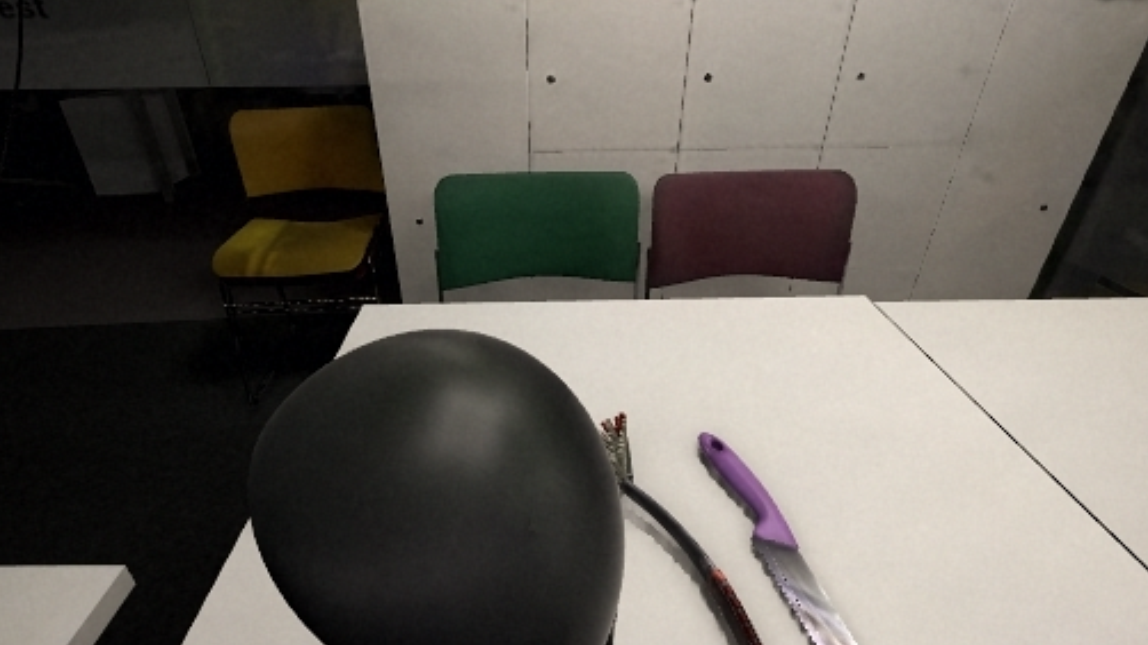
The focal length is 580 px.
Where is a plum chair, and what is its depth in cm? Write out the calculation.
Location: (819, 211)
Endpoints: (652, 235), (850, 232)
Apparent size = √((850 − 652)² + (235 − 232)²) = 198 px
Real size ≈ 46.7 cm
Depth = focal length × real size / apparent size = 580 × 46.7 / 198 = 136.8 cm
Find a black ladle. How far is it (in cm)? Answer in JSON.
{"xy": [476, 538], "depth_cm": 9.4}
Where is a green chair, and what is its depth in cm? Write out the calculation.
Location: (575, 211)
Endpoints: (436, 238), (637, 234)
Apparent size = √((637 − 436)² + (238 − 234)²) = 201 px
Real size ≈ 46.9 cm
Depth = focal length × real size / apparent size = 580 × 46.9 / 201 = 135.3 cm
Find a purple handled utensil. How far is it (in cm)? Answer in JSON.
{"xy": [822, 611], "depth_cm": 43.1}
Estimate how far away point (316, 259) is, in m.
1.585
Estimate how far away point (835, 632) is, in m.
0.418
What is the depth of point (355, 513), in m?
0.092
